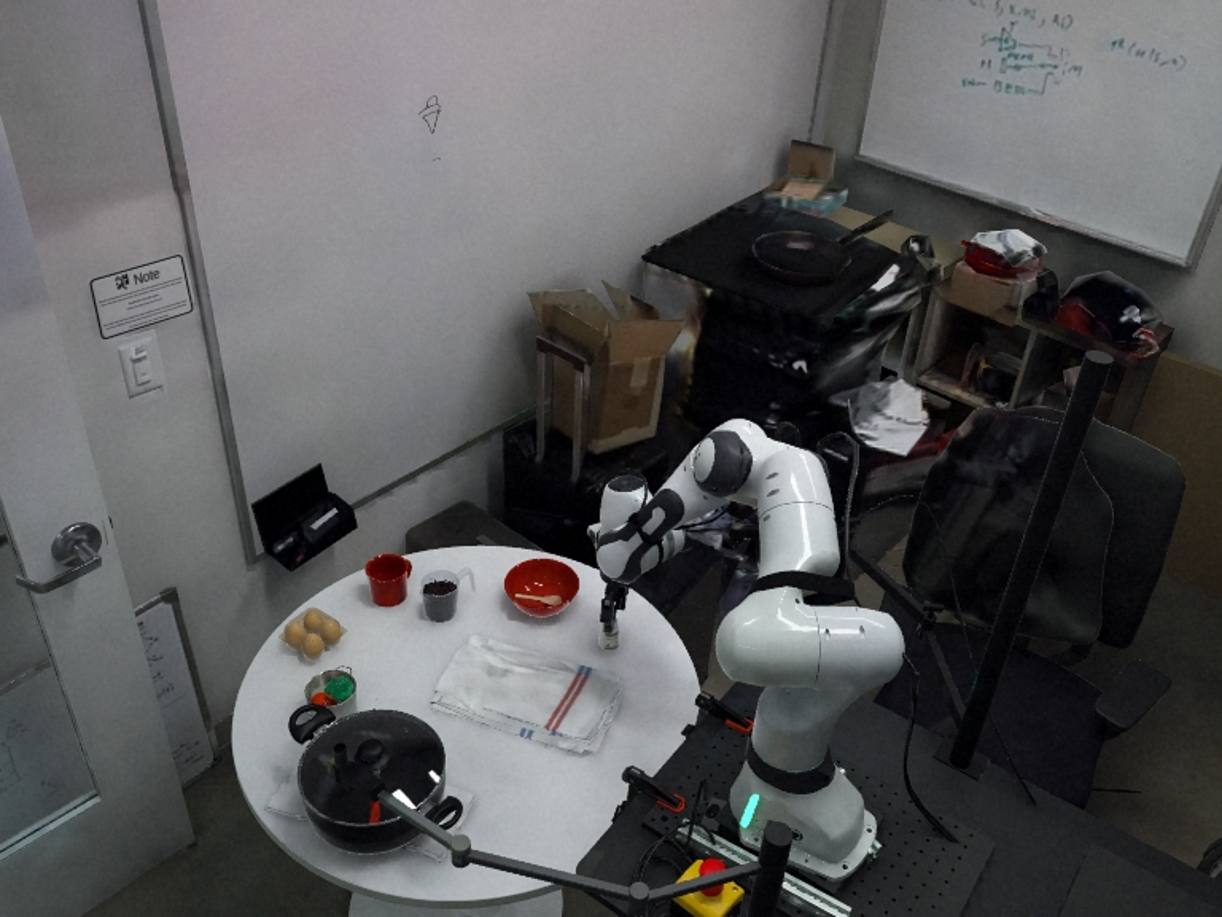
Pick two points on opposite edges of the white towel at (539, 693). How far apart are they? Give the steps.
Physical size ≈ 35.1 cm
Opposite edges: (448, 664), (612, 717)
Apparent size = √((612 − 448)² + (717 − 664)²) = 172 px
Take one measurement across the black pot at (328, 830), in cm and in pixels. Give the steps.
Physical size ≈ 16.8 cm
Opposite edges: (308, 821), (408, 842)
Apparent size = √((408 − 308)² + (842 − 821)²) = 102 px
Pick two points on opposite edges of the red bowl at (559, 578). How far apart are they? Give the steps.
Physical size ≈ 15.9 cm
Opposite edges: (504, 588), (578, 588)
Apparent size = 578 − 504 = 74 px
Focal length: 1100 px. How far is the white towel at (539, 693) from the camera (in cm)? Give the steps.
Depth = focal length × physical size ÷ apparent size = 1100 × 35.1 ÷ 172 = 224.5 cm
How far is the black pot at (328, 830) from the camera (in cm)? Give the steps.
Depth = focal length × physical size ÷ apparent size = 1100 × 16.8 ÷ 102 = 181.2 cm
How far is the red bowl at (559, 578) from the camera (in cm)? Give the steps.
Depth = focal length × physical size ÷ apparent size = 1100 × 15.9 ÷ 74 = 236.4 cm
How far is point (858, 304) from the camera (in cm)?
317.7
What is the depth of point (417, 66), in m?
2.45
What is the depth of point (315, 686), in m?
2.11
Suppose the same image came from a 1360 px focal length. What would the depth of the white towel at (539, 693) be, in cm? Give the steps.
Depth = focal length × physical size ÷ apparent size = 1360 × 35.1 ÷ 172 = 277.5 cm
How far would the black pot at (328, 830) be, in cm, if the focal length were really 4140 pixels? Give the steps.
Depth = focal length × physical size ÷ apparent size = 4140 × 16.8 ÷ 102 = 681.9 cm
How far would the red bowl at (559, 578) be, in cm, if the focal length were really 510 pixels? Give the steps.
Depth = focal length × physical size ÷ apparent size = 510 × 15.9 ÷ 74 = 109.6 cm
